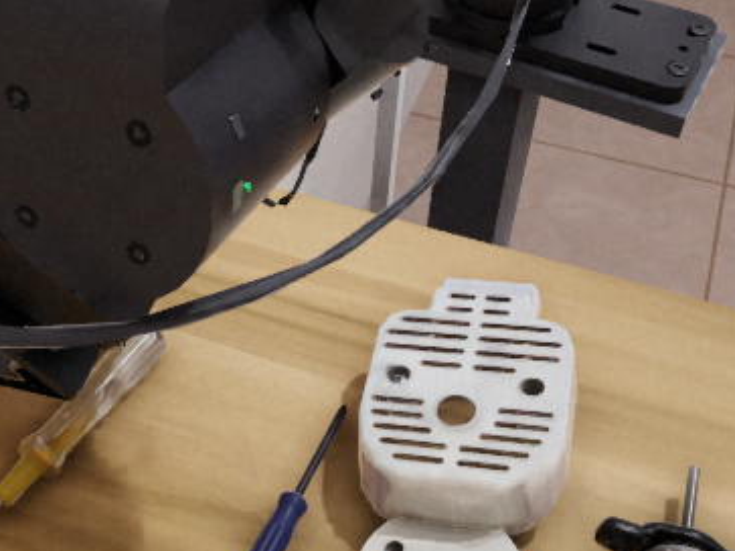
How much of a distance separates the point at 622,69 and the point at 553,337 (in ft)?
0.662

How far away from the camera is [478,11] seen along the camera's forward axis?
0.554m

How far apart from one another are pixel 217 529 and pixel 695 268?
154.9 cm

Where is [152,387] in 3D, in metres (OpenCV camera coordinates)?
(-0.081, 0.042, 0.407)

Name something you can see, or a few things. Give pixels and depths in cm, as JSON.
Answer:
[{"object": "white motor cover", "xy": [436, 545], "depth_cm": 35.5}, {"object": "blue screwdriver", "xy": [280, 529], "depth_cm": 35.8}]

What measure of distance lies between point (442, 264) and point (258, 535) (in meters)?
0.150

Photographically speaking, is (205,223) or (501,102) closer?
(205,223)

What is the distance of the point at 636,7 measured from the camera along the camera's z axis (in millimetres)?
580

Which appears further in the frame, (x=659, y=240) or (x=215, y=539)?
(x=659, y=240)

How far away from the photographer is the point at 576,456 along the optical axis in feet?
1.305

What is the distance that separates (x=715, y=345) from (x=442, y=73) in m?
1.749

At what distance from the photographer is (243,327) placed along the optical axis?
431mm

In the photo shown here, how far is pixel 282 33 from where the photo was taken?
23.0 cm

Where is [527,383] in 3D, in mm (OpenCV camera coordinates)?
(54, 37, 377)

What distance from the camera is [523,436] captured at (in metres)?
0.358

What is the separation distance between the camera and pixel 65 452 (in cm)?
37.6

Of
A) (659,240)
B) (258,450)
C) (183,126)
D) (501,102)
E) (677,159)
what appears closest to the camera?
(183,126)

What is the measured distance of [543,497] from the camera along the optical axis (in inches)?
14.14
